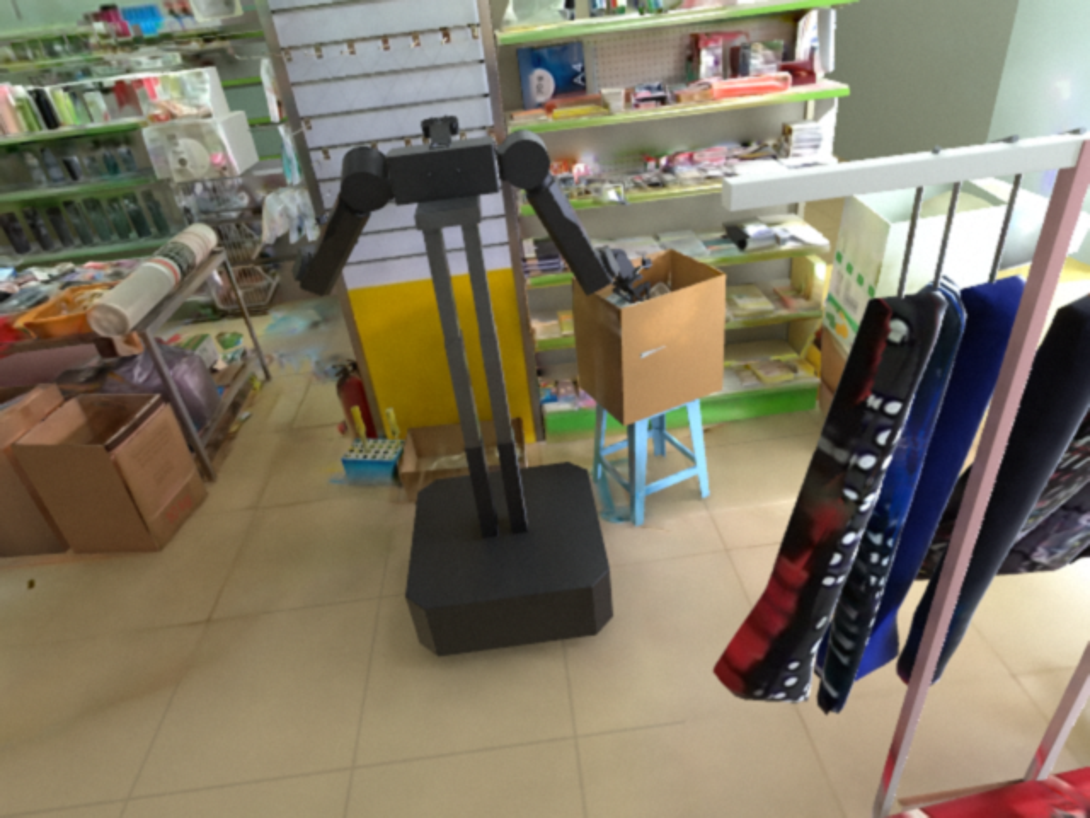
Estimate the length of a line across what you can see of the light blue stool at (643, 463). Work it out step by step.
Physical size: about 43.3 cm
Edges: (592, 465), (704, 461)
Size in pixels = sqrt((704 - 592)^2 + (465 - 461)^2) = 112 px
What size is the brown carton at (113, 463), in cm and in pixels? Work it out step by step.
Physical size: about 71.1 cm
Edges: (73, 397), (163, 546)
Size in pixels = sqrt((163 - 73)^2 + (546 - 397)^2) = 174 px
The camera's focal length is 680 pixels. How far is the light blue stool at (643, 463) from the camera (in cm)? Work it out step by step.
Depth = focal length * physical size / size in pixels = 680 * 43.3 / 112 = 262.9 cm
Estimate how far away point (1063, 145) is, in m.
0.738
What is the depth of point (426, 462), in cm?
296.2
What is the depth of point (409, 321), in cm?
267.0
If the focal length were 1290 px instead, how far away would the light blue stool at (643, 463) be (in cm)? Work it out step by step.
Depth = focal length * physical size / size in pixels = 1290 * 43.3 / 112 = 498.7 cm
